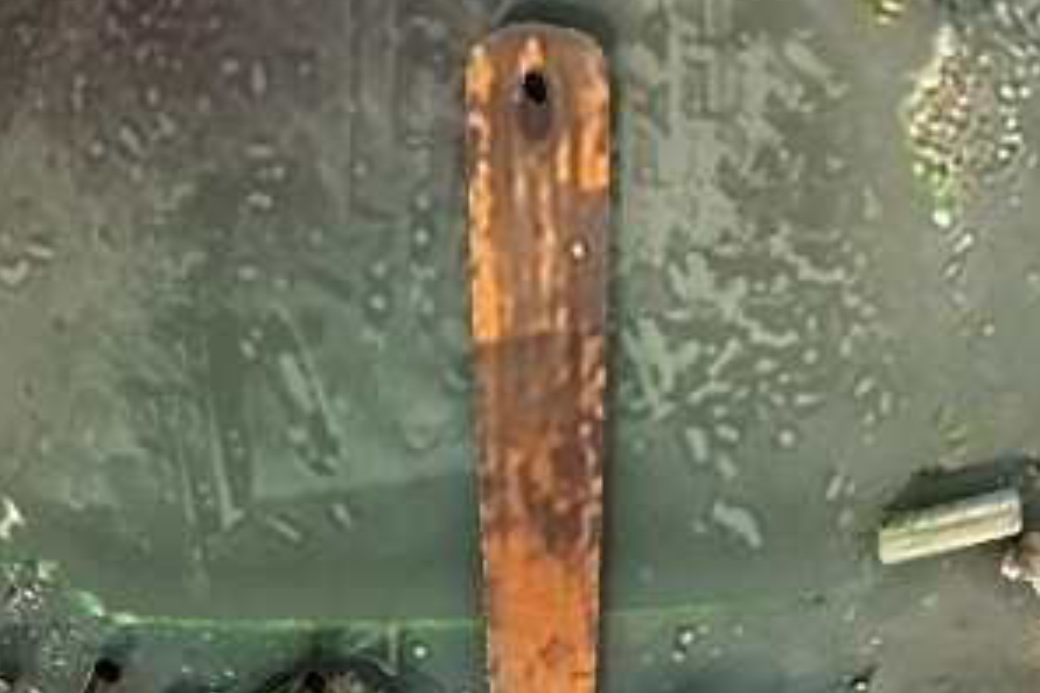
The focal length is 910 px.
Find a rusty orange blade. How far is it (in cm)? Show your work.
Pixel: (534, 351)
Edge pixels: (477, 437), (602, 437)
Size in the image = 602 - 477 = 125 px
Real size: about 2.1 cm
Depth = focal length * real size / size in the image = 910 * 2.1 / 125 = 15.3 cm
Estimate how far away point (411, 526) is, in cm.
16.2
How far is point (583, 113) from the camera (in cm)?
13.7
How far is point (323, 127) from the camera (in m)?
0.140
